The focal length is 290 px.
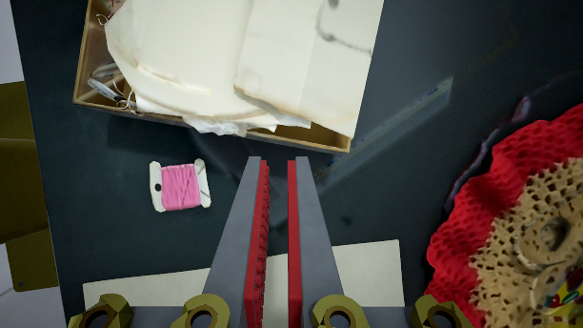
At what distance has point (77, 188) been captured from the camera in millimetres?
213

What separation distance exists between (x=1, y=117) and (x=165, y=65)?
807 mm

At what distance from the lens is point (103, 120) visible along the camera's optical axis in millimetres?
212

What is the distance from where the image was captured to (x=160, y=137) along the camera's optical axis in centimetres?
21.4

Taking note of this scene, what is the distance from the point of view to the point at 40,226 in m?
0.425

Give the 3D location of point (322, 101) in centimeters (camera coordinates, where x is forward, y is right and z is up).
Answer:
(15.7, 1.7, 3.4)

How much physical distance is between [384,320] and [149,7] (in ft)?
0.598

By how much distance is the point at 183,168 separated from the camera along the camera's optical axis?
210mm

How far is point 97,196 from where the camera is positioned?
21.4cm

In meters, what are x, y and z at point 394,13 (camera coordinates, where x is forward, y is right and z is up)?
(0.217, 0.077, 0.112)

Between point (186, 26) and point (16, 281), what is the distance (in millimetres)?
887

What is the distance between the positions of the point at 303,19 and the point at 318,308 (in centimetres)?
14.1

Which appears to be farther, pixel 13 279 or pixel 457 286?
pixel 13 279

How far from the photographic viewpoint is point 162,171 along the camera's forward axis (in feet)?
0.686

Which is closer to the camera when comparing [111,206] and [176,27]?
[176,27]

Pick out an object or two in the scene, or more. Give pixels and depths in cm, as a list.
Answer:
- pink floss card (180, 186): 21.0 cm

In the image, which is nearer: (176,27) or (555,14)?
(176,27)

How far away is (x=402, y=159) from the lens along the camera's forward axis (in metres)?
0.222
